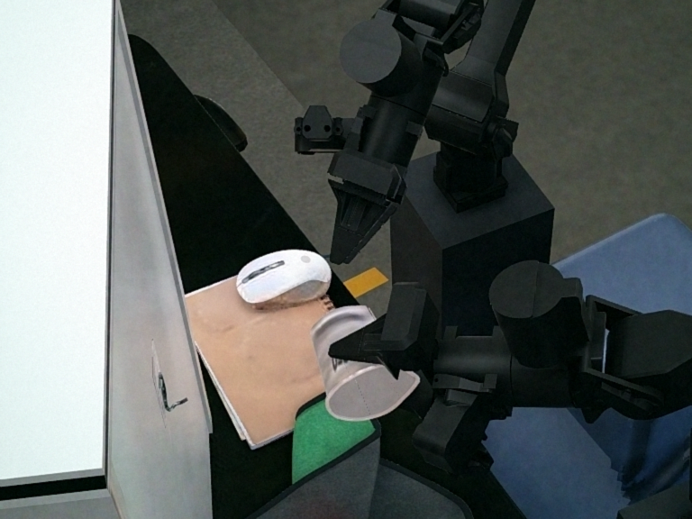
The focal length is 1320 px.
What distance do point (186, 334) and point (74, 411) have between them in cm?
51.0

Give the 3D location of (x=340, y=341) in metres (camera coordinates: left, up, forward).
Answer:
(0.005, -0.068, 1.090)

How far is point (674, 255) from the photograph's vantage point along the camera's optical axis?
137.0cm

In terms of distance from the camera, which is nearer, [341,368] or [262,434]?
[341,368]

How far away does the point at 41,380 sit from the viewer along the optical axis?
2.085ft

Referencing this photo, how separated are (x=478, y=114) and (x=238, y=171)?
1.042 ft

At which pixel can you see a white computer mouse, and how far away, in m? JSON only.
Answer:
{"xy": [288, 276], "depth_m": 1.361}

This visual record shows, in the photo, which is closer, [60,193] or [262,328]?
[60,193]

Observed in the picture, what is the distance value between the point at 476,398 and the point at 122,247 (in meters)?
0.359

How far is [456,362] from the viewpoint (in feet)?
3.442

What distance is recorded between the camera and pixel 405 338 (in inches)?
39.36

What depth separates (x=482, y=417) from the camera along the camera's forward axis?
41.38 inches

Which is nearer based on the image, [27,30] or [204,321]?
[27,30]

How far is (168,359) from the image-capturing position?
97.2 cm

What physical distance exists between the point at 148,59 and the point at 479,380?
0.803 metres

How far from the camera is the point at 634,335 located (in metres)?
1.005

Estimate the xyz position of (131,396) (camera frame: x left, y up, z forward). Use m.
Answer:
(0.123, -0.079, 0.753)

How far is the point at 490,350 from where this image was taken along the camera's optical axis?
41.07 inches
